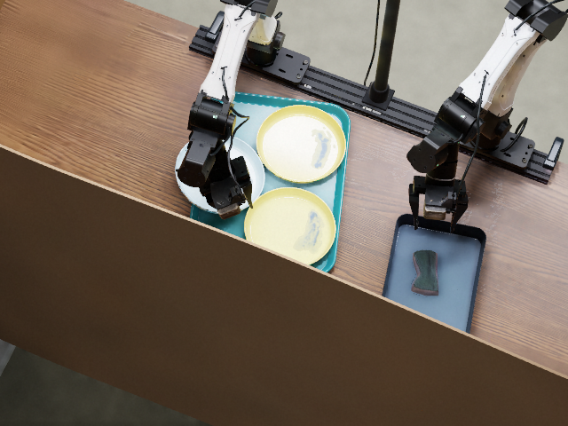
Estimate how far from the lens the spot at column 89, row 292 is.
A. 7.7 feet
B. 4.5 feet
C. 23.0 feet
D. 13.3 feet
D
Depth estimate for the dark green sponge at column 429, row 268, please.
A. 14.6 feet
B. 6.8 feet
A
The yellow rimmed dirty plate at column 295, row 151 is it farther from camera than the spot at column 51, row 185?
A. No
B. Yes
B
How far does the spot at column 467, row 235 lie from the point of view of this shot?
A. 21.5 feet
B. 14.8 feet
B
If you measured from the camera, would the spot at column 564, row 421 or the spot at column 459, row 249 be closer?
A. the spot at column 564, row 421
B. the spot at column 459, row 249
A
depth from camera for the spot at column 387, row 74
A. 7.3 feet
B. 15.0 feet
B
Find the depth of the spot at column 246, row 35.
A. 24.7 feet
B. 13.9 feet
C. 4.4 feet
D. 7.8 feet
B
